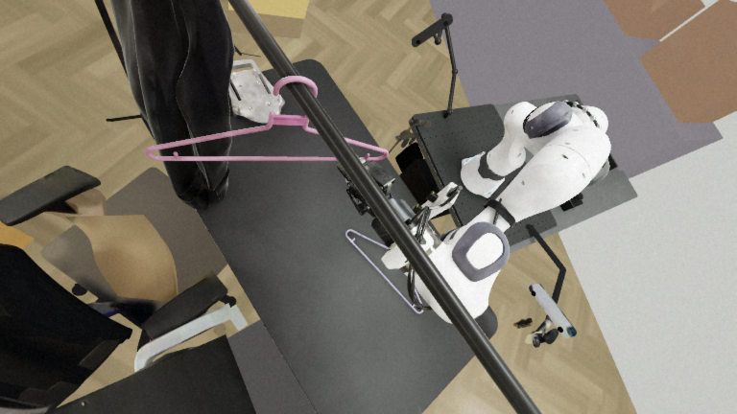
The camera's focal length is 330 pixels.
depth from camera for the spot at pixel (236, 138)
From the lens, the spot at pixel (236, 138) is about 114.4 centimeters away.
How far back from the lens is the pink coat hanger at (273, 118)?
The distance from the camera to the pink coat hanger at (273, 118) is 45.0 centimeters.
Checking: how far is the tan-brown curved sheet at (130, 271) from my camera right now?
The z-distance from the camera to the tan-brown curved sheet at (130, 271) is 104.4 centimeters.
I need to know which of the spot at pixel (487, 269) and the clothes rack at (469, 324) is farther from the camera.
Of the spot at pixel (487, 269) and the clothes rack at (469, 324), the more remote from the camera is the spot at pixel (487, 269).
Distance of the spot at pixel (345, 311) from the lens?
The depth of the spot at pixel (345, 311) is 106.2 centimeters.
